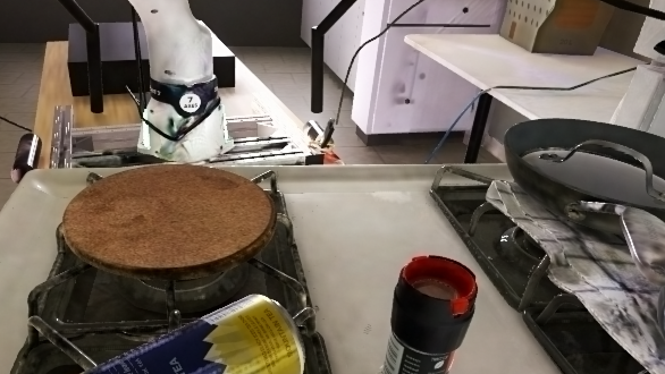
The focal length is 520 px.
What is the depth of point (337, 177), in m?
0.624
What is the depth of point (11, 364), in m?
0.363
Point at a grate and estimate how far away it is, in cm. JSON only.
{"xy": [541, 317], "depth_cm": 40.7}
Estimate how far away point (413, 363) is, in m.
0.277
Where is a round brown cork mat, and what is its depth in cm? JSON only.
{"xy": [127, 211], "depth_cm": 45.4}
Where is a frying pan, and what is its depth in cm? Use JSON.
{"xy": [658, 236], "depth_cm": 31.7}
